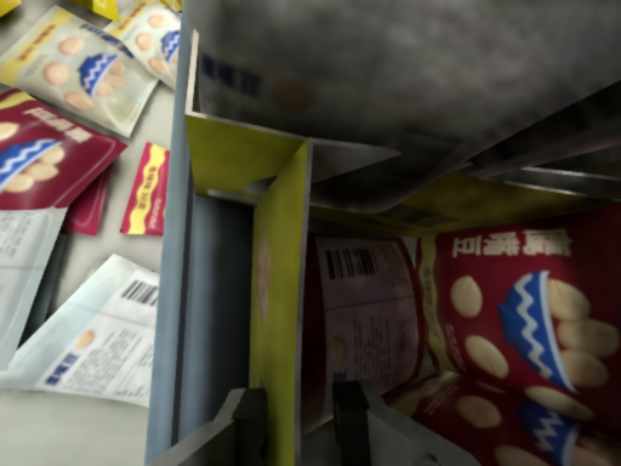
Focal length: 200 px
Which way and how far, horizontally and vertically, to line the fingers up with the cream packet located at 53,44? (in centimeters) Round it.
24 cm left / 26 cm up
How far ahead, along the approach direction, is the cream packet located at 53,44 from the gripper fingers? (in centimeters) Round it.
8 cm
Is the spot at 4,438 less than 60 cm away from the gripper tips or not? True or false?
true
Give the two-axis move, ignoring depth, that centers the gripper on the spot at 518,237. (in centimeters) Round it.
12 cm right / 7 cm up
